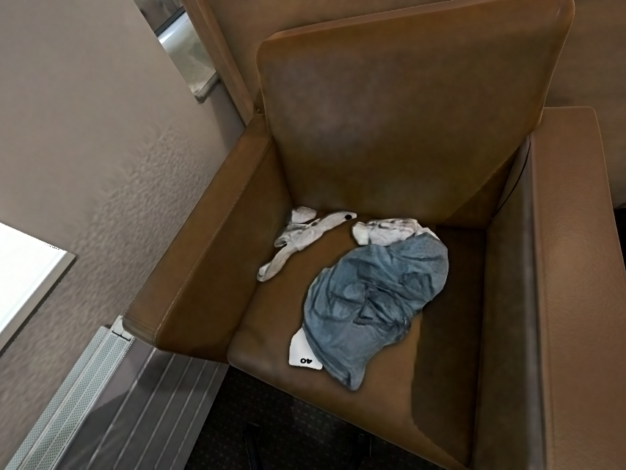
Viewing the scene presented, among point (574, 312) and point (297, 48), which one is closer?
point (574, 312)

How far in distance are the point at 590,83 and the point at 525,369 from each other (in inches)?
25.42

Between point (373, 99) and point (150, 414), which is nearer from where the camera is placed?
point (373, 99)

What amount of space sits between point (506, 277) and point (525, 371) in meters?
0.181

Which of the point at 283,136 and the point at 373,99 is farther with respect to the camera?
the point at 283,136

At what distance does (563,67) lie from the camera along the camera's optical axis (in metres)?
0.585

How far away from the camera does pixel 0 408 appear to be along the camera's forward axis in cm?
48.9

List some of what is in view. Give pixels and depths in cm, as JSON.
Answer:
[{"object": "blue-grey cloth", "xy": [378, 316], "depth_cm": 61.2}]

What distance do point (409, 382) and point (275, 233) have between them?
1.669ft

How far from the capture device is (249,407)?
0.998 m

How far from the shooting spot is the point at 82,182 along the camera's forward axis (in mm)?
553

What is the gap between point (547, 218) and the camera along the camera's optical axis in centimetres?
42.3

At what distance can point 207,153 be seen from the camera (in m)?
0.860

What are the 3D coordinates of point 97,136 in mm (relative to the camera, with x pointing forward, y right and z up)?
(566, -477, 216)

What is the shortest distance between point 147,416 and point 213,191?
588mm

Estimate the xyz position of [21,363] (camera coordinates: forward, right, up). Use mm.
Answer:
(507, -585, -257)

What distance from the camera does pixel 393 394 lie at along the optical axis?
553 mm

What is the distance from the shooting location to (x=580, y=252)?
0.388 meters
